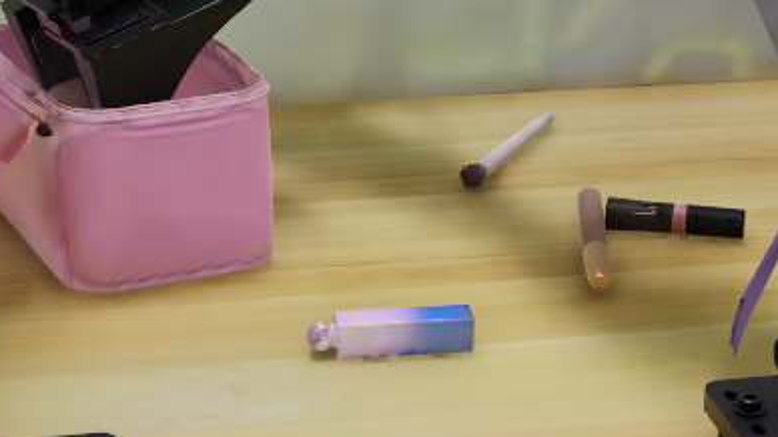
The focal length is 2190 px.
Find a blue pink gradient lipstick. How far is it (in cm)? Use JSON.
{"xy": [436, 337], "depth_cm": 108.0}
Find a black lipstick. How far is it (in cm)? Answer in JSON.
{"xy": [712, 227], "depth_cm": 122.7}
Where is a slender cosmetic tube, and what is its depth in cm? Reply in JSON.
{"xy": [592, 247], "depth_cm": 118.3}
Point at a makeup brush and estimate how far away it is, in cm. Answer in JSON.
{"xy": [512, 143], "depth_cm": 135.5}
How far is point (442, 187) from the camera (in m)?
1.310
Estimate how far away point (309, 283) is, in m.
1.167
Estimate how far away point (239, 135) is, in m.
1.156
